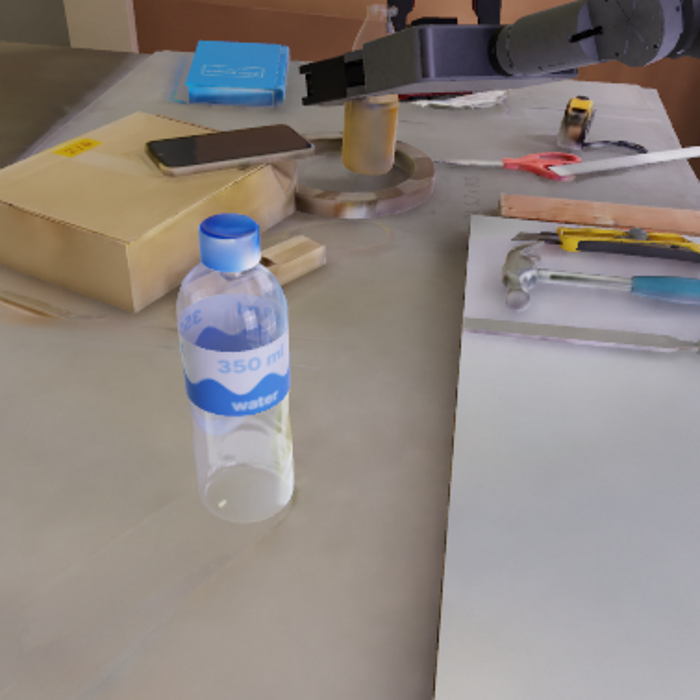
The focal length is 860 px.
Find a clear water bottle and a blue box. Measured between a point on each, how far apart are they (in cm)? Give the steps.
Clear water bottle: pixel (237, 465), depth ≈ 53.6 cm
Blue box: pixel (239, 67), depth ≈ 126.3 cm
Offset in the image plane ≈ 55.2 cm
Depth offset = 126.3 − 53.6 = 72.7 cm
Straight-line distance = √(offset in the image plane² + depth offset²) = √(55.2² + 72.7²) = 91.3 cm
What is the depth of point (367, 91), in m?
0.806
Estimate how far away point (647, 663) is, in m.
0.476
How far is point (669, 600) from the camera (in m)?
0.513
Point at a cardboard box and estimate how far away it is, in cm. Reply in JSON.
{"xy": [143, 241], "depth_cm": 75.2}
